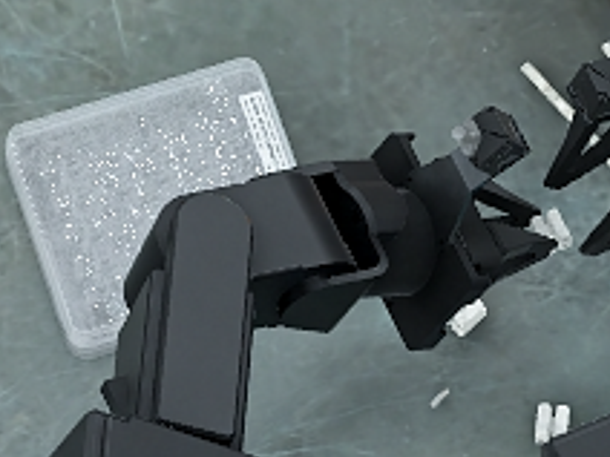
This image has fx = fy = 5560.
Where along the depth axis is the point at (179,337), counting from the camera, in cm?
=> I'd estimate 280 centimetres.
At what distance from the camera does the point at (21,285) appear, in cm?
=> About 310 centimetres.
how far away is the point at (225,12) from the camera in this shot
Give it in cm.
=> The point at (225,12) sits about 317 centimetres away.
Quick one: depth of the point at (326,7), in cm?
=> 317 centimetres, roughly.
